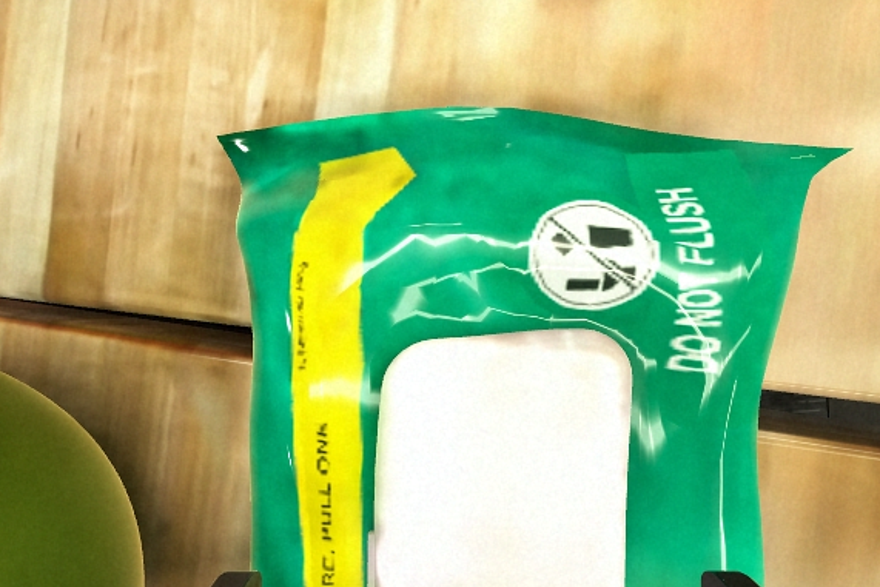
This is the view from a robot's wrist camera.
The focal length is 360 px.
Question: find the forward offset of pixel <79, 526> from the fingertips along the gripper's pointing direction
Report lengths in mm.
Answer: around 15 millimetres

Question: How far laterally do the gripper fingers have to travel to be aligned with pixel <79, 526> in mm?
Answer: left: 99 millimetres

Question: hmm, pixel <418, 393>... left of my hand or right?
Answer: left

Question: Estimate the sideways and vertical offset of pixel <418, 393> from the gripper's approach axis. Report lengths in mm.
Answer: left: 13 millimetres and up: 37 millimetres

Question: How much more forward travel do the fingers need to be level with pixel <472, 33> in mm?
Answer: around 58 millimetres

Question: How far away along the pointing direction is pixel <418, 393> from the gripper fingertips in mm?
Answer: around 11 millimetres

